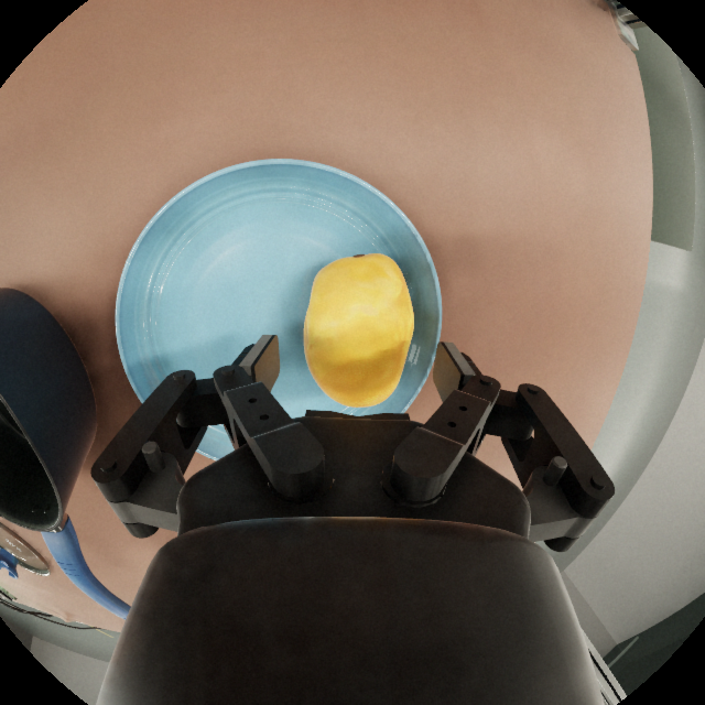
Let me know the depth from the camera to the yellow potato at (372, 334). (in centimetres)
15.1 cm
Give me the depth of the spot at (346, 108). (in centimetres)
14.2 cm
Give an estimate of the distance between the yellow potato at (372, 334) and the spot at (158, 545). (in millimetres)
351 mm
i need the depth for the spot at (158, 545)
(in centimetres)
25.4 cm
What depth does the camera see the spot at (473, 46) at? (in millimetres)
131 mm
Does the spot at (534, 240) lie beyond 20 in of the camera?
no
